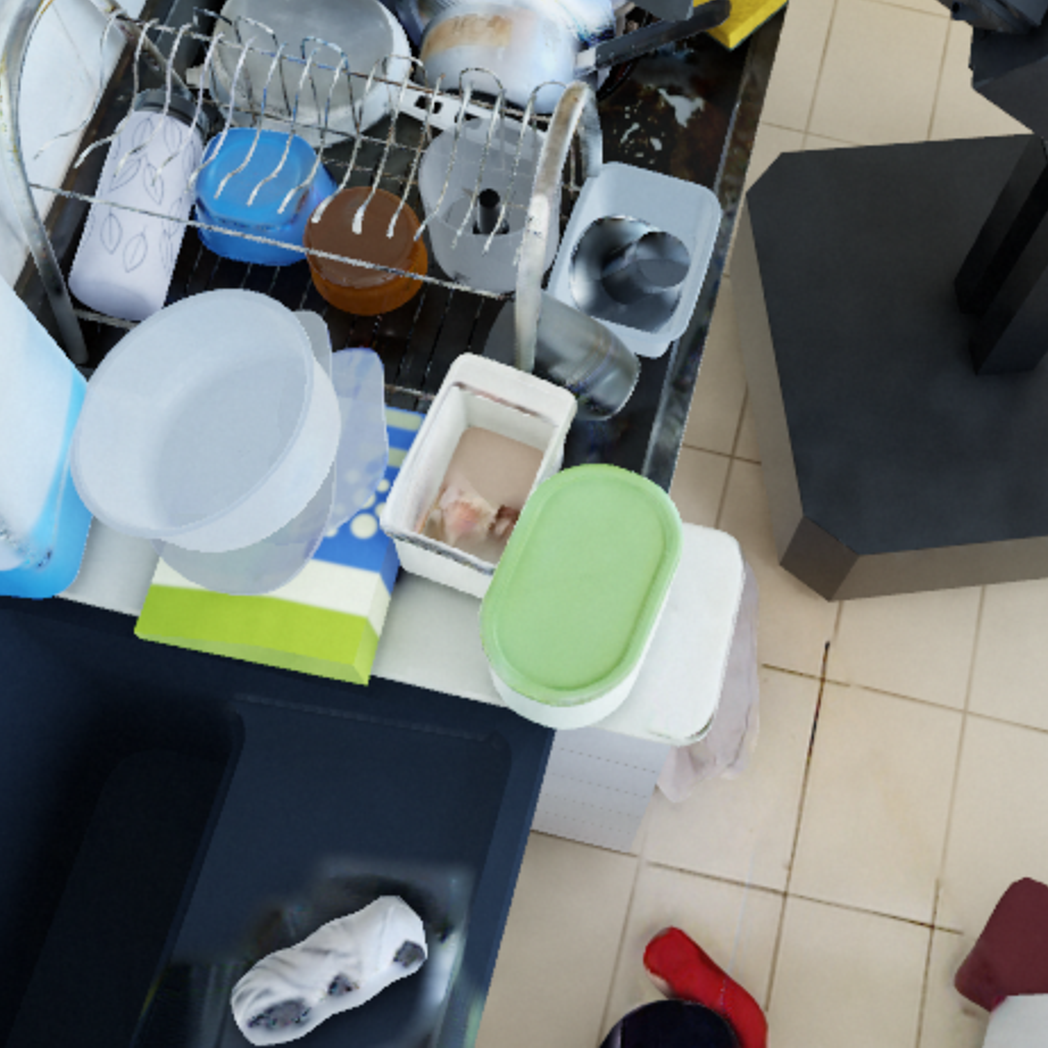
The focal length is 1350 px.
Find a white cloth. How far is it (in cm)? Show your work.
Location: (369, 942)
Edge pixels: (236, 1021), (422, 921)
Size in pixels = √((422 - 236)² + (1021 - 921)²) = 211 px
Real size ≈ 14.0 cm
Depth = focal length · real size / size in pixels = 1350 · 14.0 / 211 = 89.6 cm
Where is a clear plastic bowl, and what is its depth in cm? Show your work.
Location: (214, 408)
Edge pixels: (179, 545), (243, 289)
Size in pixels = √((243 - 179)² + (545 - 289)²) = 264 px
Real size ≈ 18.3 cm
Depth = focal length · real size / size in pixels = 1350 · 18.3 / 264 = 93.6 cm
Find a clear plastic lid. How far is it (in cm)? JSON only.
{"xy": [267, 555], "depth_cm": 91.8}
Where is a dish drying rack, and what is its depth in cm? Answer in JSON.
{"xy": [549, 171], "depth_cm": 88.8}
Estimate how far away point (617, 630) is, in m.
0.873
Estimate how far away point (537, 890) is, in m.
1.769
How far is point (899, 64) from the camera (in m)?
2.271
